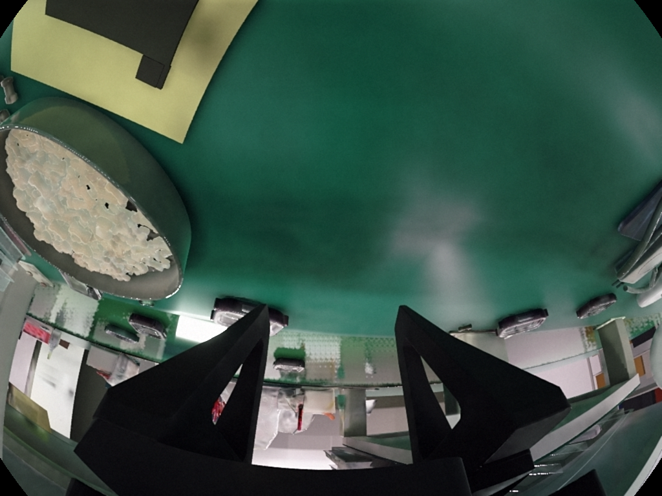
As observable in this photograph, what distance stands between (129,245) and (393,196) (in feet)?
0.39

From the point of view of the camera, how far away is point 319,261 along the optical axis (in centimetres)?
12.3

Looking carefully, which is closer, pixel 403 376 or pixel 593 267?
pixel 403 376

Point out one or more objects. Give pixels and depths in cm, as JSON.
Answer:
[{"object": "metal shelf support", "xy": [617, 334], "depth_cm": 26.6}, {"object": "dark purple case", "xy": [509, 325], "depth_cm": 18.7}]

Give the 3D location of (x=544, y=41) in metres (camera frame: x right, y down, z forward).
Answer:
(0.055, -0.053, 0.039)

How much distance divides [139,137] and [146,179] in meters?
0.01

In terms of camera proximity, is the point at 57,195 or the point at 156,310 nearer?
the point at 57,195

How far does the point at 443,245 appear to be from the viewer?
11.2 cm

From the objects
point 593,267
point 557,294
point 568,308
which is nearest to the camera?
point 593,267

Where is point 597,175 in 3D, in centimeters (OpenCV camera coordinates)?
(11.1, -3.0, 7.0)

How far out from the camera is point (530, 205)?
0.09 metres

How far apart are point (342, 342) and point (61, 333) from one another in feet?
2.80

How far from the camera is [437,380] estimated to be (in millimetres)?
557

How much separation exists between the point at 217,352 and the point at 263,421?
617mm

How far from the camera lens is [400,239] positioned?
0.11 metres

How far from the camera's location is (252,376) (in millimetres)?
90

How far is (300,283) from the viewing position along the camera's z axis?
0.464ft

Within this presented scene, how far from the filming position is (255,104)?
62 millimetres
